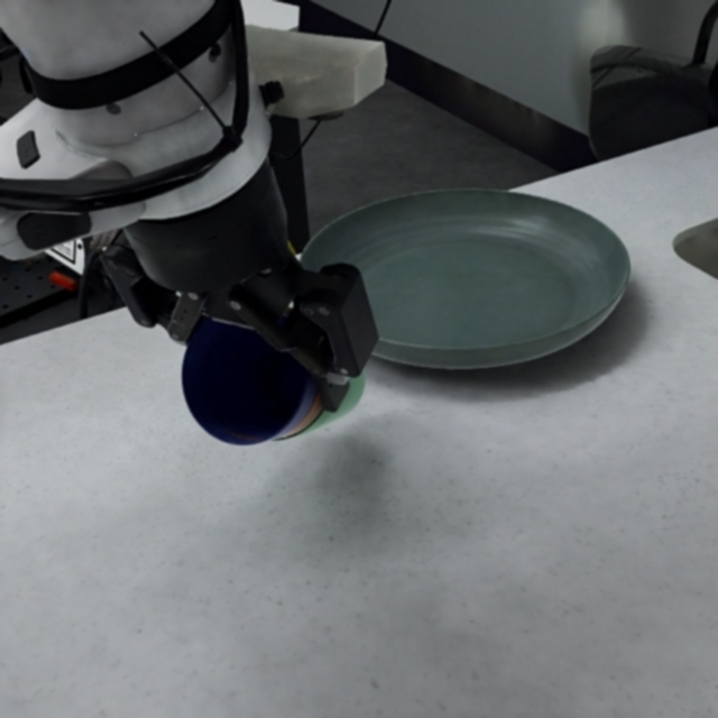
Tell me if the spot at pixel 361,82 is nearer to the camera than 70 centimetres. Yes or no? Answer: Yes
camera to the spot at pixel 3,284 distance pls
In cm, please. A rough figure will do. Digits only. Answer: 105
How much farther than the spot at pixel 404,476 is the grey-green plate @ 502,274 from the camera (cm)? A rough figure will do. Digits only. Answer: 19
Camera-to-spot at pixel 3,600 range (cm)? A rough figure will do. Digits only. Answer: 60
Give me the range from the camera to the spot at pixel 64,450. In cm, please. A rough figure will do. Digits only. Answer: 71
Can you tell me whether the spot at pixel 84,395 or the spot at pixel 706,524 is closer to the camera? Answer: spot at pixel 706,524
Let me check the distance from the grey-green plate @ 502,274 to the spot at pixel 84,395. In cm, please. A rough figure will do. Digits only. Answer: 33
